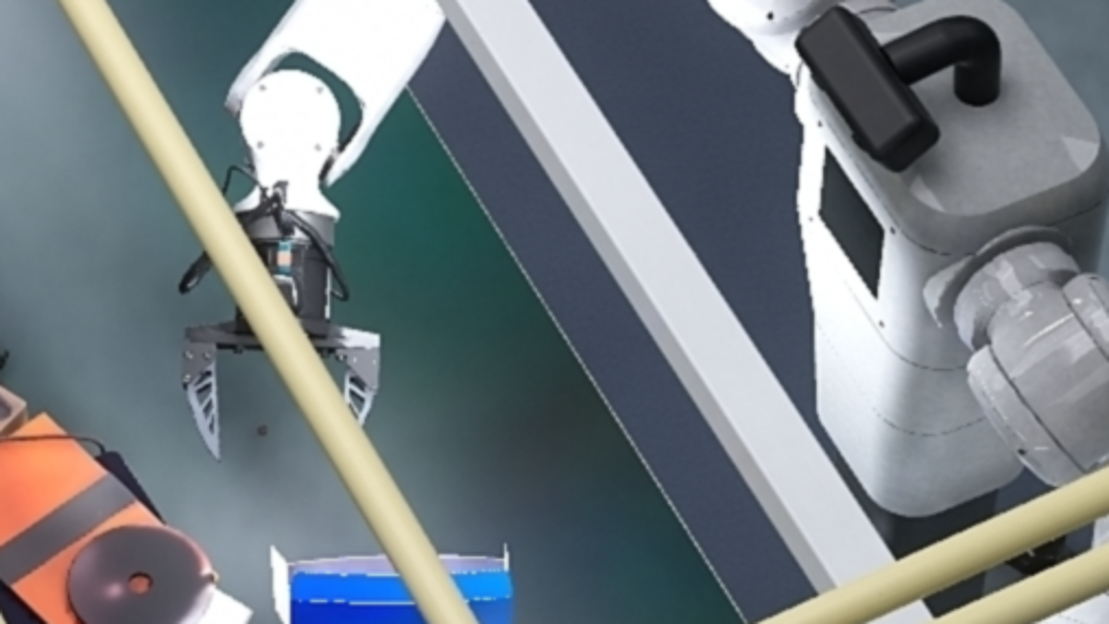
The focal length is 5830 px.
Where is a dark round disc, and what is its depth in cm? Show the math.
Position in the image: (164, 553)
Opposite edges: (65, 585), (213, 585)
Span in the image = 213 − 65 = 148 px
Actual span ≈ 11.2 cm
Depth = focal length × actual span ÷ span in the image = 5830 × 11.2 ÷ 148 = 441.2 cm
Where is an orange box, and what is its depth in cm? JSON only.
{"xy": [75, 500], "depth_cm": 445.3}
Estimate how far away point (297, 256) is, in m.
4.467
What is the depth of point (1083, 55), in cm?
591.0
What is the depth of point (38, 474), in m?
4.468
